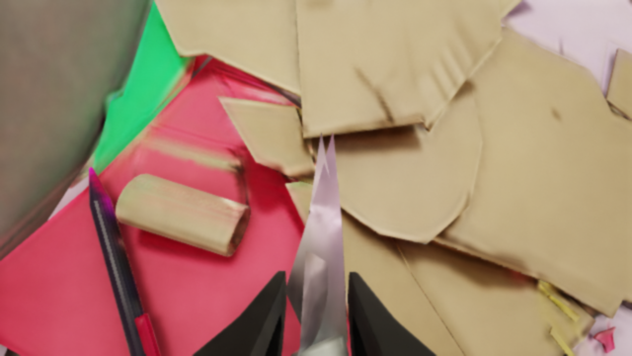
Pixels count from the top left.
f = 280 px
**The black writing implement at pixel 104,214 vs the red snippet at pixel 608,337: is the first one nearer the camera? Reply YES or NO.**
YES

**How far away from the viewer does the small cardboard roll at pixel 151,209 sit, in cm?**
16.0 centimeters

**Estimate the distance that separates the small cardboard roll at pixel 151,209 and the surface at 534,79. Answer in cm.**
35.2 centimeters

**When you look at this photo, can you tell me which of the two, the surface at 404,122 or the surface at 108,311, is positioned farther away from the camera that took it?**
the surface at 404,122

**Using depth, how far is the black writing implement at pixel 104,214 from the red snippet at pixel 608,337, in cm?**
35.8 centimeters

**For this image, is the surface at 21,331 less than 40 centimeters away from the camera? Reply YES or NO.**
YES

**What is the direct line distance between the surface at 490,230 and the surface at 404,122, in cm?**
10.7 centimeters

